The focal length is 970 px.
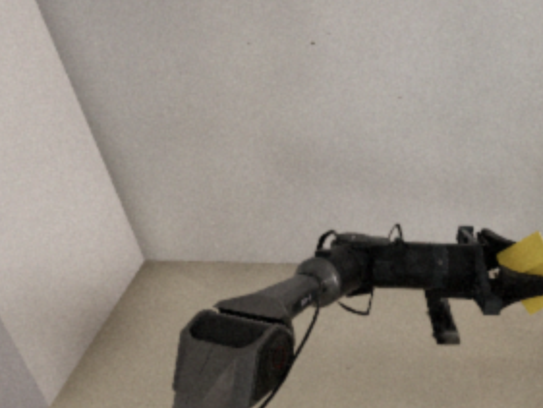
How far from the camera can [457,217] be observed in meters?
1.418

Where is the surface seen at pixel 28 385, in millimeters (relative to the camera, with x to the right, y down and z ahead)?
(-356, 266, 1447)

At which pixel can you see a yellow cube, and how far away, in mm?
(518,254), 1165 mm

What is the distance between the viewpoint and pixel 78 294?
1527 millimetres

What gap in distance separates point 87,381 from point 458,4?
781 mm

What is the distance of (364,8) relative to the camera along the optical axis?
125.5 cm

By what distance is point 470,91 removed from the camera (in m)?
1.278

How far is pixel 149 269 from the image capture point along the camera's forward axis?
5.506ft

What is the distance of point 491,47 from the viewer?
122.7 centimetres

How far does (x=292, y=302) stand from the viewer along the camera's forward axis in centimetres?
99.7

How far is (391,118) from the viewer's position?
1.348 metres

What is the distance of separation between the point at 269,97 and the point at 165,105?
0.572ft

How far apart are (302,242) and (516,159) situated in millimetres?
391

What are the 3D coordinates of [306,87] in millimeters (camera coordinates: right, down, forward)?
(50, -164, 1364)

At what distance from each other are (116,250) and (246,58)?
441 mm
